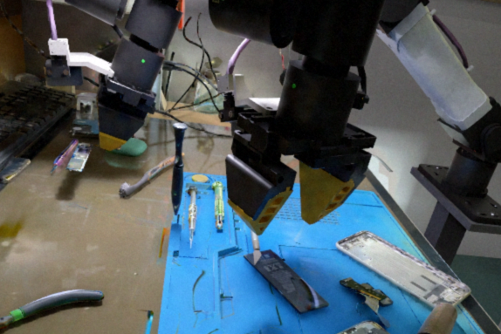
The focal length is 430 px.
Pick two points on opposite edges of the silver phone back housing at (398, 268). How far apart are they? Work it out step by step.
Actual span ~ 13.9 cm
Edges: (344, 238), (459, 302)
Apparent span = sqrt((459 - 344)**2 + (302 - 238)**2) = 132 px
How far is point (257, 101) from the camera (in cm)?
36.7
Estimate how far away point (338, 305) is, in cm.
40.8
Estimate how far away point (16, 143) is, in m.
0.61
